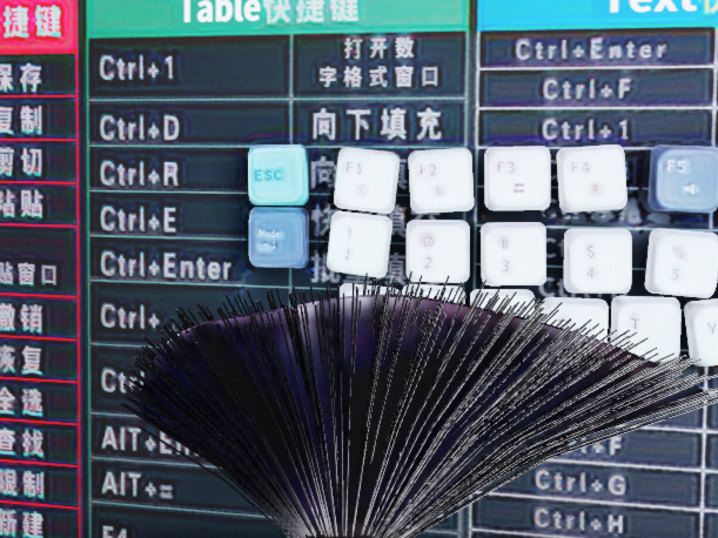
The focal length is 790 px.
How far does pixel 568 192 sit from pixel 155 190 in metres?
0.120

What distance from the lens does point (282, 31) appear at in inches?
8.82

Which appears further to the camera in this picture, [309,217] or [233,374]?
[309,217]

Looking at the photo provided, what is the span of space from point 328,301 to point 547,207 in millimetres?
145

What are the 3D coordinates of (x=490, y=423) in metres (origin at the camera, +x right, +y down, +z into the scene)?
(0.014, 0.016, 0.086)

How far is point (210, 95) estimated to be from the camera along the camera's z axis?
0.229 metres

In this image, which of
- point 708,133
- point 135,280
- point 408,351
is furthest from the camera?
point 135,280

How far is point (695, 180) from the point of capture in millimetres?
205

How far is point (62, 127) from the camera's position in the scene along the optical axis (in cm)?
23.6

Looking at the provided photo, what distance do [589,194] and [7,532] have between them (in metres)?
0.208

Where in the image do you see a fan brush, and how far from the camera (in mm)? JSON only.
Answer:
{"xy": [313, 432], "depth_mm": 87}

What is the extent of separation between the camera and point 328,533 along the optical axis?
0.299 feet

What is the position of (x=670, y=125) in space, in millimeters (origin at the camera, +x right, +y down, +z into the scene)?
(84, -39, 215)

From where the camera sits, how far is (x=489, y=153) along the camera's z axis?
21.2cm

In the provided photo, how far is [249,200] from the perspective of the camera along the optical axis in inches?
9.13

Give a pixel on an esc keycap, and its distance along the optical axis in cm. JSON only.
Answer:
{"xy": [273, 168], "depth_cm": 21.8}

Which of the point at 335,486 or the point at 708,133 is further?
the point at 708,133

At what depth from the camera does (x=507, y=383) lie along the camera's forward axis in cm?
8.5

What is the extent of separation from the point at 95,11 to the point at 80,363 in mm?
109
